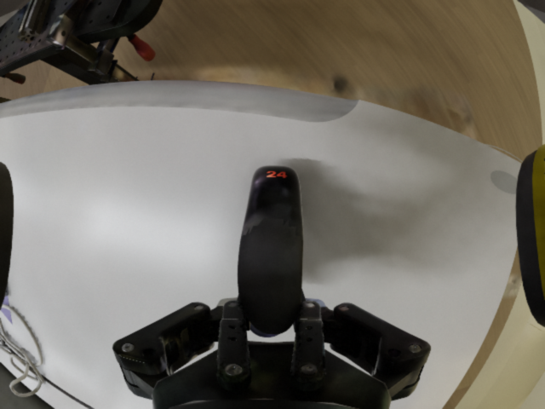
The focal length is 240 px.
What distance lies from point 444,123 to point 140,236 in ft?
4.142

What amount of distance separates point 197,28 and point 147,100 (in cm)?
99.2

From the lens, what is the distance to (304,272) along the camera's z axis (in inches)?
9.12

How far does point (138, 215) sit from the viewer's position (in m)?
0.227

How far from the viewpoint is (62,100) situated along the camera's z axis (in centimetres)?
21.6

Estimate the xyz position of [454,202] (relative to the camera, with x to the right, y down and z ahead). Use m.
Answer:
(0.212, -0.002, 0.224)

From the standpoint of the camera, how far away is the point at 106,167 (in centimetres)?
22.3

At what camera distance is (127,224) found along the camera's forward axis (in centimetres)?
22.9

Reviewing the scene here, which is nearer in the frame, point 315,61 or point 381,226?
point 381,226

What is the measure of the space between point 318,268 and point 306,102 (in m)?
0.165

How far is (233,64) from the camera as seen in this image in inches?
35.23

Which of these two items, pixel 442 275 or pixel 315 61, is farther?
pixel 315 61

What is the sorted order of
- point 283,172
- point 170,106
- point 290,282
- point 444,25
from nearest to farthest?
point 290,282, point 283,172, point 170,106, point 444,25

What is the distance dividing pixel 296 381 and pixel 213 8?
1318mm

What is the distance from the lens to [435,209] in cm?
22.5

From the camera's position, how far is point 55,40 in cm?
14.9

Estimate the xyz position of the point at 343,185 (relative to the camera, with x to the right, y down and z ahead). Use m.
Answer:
(0.068, -0.018, 0.224)

